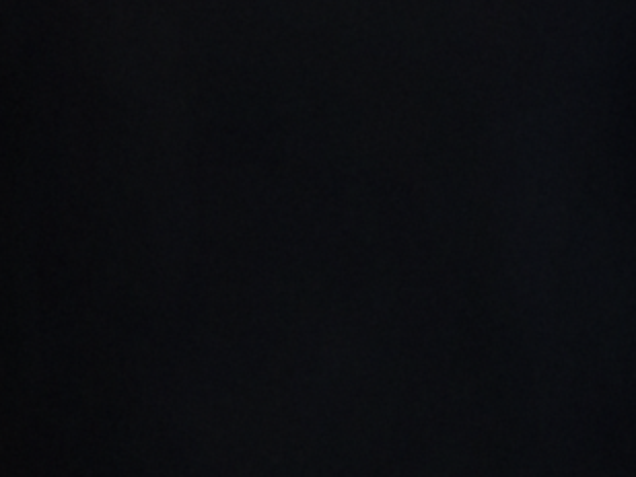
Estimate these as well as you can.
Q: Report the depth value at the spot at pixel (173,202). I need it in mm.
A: 100 millimetres.
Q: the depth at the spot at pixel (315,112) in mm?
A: 101 millimetres.
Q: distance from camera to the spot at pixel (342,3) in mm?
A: 102 millimetres.
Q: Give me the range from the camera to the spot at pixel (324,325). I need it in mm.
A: 101 millimetres.
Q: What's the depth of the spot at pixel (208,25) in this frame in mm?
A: 101 millimetres.
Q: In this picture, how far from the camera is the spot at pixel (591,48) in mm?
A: 107 millimetres.
